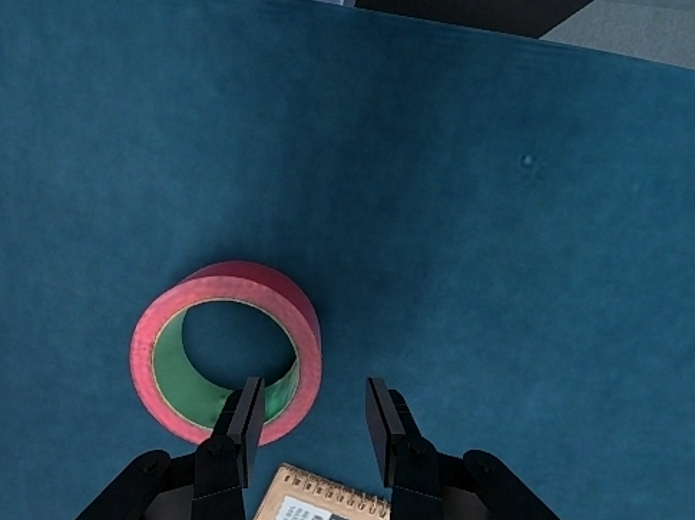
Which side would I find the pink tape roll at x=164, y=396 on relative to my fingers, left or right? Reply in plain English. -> Looks like left.
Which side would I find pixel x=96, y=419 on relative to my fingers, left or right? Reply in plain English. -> Looks like left.
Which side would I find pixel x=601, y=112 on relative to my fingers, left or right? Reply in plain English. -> Looks like right.
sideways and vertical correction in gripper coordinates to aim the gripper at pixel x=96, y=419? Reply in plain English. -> Move the gripper 0.152m left and 0.061m down.
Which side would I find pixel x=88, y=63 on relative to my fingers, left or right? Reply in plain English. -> Looks like left.
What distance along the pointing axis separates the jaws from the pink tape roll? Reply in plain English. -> About 0.028m, forward only.
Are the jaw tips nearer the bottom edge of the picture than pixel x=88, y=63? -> Yes.
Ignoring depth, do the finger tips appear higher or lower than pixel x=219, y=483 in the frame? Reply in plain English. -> In the frame, the finger tips appear higher than pixel x=219, y=483.
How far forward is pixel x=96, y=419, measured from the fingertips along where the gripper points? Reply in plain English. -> I'd say 0.066m.
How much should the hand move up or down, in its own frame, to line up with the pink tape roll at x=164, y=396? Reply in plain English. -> It's 0.017m down.
